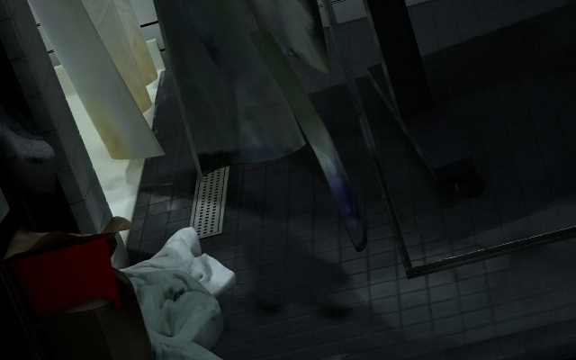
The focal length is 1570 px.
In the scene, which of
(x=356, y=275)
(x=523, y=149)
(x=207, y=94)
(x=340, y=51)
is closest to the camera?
(x=340, y=51)

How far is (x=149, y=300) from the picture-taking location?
9.298 ft

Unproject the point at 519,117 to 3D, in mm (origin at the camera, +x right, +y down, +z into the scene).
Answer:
(466, -126, 3154)

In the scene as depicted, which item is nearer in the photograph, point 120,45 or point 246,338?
point 246,338

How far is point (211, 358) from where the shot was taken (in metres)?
2.622

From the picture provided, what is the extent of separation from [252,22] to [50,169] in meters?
0.493

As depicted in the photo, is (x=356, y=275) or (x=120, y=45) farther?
(x=120, y=45)

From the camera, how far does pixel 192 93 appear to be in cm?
239.8

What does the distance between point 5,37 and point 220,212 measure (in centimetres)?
63.6

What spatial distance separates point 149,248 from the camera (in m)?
3.100

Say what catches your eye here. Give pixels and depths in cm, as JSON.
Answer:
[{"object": "green towel", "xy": [249, 44], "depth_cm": 238.8}, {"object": "bag", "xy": [65, 294], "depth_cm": 251.8}, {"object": "shower curtain", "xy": [112, 69], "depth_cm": 318.6}]

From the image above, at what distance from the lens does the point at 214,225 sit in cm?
310.6

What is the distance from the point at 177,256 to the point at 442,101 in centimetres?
73.2

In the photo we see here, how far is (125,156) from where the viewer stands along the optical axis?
3.322 m

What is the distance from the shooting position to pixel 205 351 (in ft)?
8.702

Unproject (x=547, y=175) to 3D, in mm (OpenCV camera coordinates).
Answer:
(482, -8, 2916)

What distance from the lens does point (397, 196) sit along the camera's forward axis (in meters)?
3.012

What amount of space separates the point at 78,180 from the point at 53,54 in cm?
112.9
